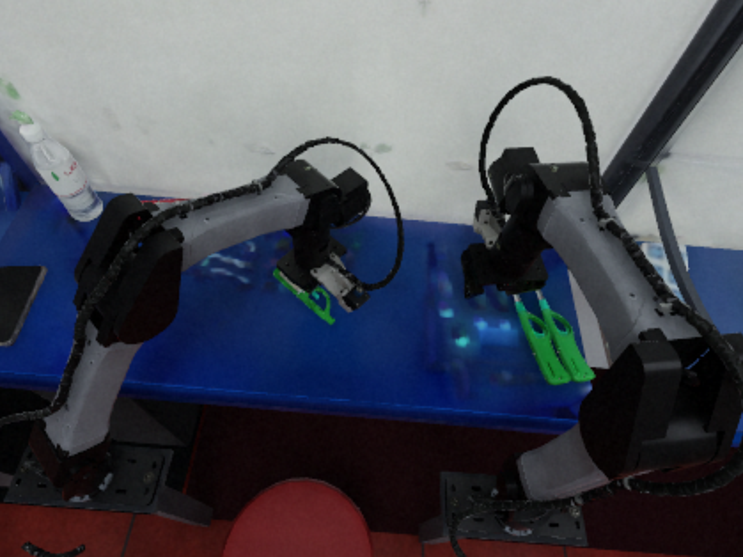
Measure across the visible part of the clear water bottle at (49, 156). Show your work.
Real size ≈ 23.4 cm
Endpoints: (15, 111), (95, 217)
Size in pixels = √((95 − 15)² + (217 − 111)²) = 133 px
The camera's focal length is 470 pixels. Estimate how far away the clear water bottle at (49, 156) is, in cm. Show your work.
Depth = focal length × real size / size in pixels = 470 × 23.4 / 133 = 82.7 cm
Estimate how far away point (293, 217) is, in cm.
57.2
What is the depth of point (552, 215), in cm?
46.9
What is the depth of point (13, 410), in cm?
104.0
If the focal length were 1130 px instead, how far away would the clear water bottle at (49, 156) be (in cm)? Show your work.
Depth = focal length × real size / size in pixels = 1130 × 23.4 / 133 = 198.8 cm
